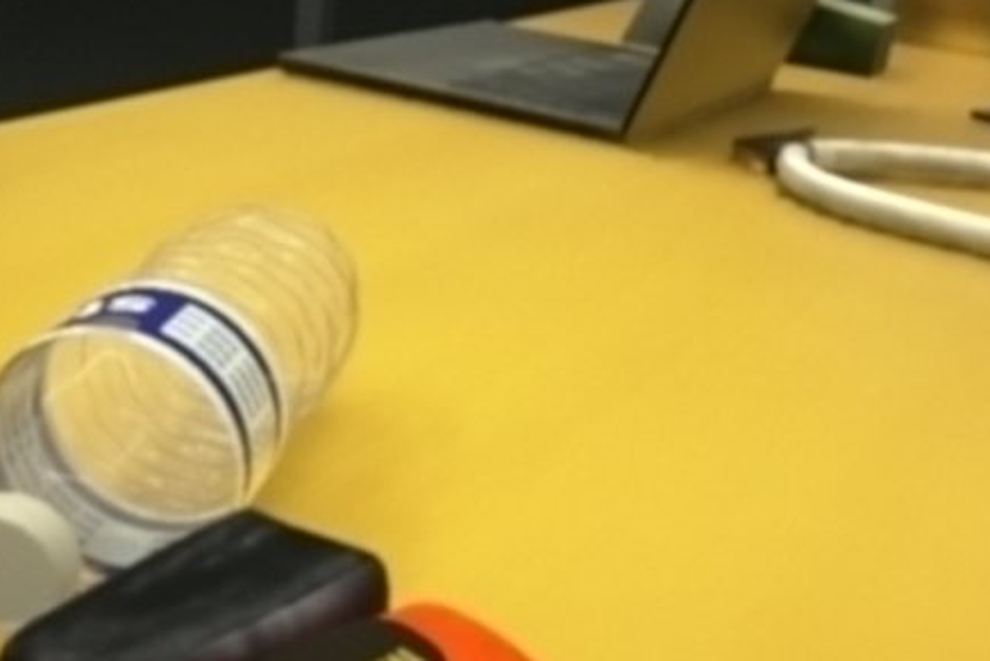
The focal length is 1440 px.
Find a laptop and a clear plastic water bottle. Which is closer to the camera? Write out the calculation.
Laptop: pixel (693, 67), depth ≈ 87.6 cm
Clear plastic water bottle: pixel (141, 453), depth ≈ 29.5 cm
Compare the depths: 29.5 < 87.6
Answer: clear plastic water bottle
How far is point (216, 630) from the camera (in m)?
0.243
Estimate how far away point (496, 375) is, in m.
0.487
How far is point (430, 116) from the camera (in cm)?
86.6
